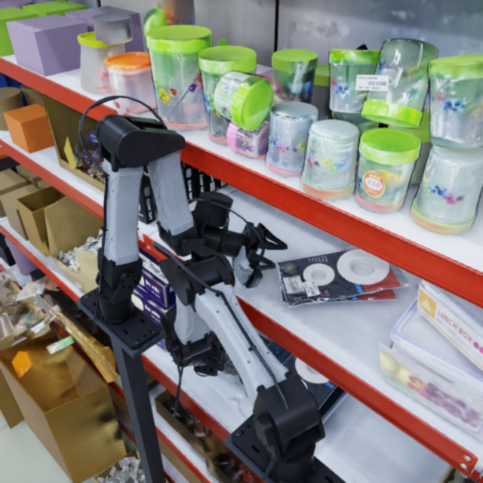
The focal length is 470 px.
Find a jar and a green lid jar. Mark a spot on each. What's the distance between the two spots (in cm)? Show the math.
Jar: pixel (391, 99), depth ≈ 66.6 cm
Green lid jar: pixel (394, 165), depth ≈ 66.0 cm
Difference in the image plane ≈ 9.5 cm
Depth difference = 66.6 - 66.0 = 0.6 cm
Distance = sqrt(difference in the image plane^2 + depth difference^2) = sqrt(9.5^2 + 0.6^2) = 9.5 cm
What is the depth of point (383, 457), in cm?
107.4
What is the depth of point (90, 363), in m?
1.73
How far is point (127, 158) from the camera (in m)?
0.76
